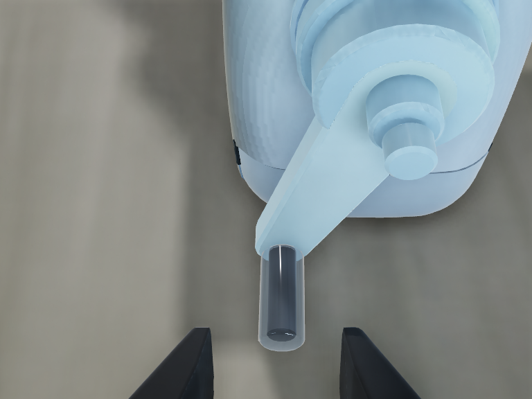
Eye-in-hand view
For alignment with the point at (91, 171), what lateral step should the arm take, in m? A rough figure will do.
left 0.05
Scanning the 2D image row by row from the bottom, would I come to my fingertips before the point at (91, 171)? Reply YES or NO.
YES
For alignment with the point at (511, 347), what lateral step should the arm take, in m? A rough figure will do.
right 0.05
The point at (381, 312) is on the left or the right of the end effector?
right
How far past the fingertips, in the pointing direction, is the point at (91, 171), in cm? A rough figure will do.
7
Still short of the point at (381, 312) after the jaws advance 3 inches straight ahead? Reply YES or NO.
NO
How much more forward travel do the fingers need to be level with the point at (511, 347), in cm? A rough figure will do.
2
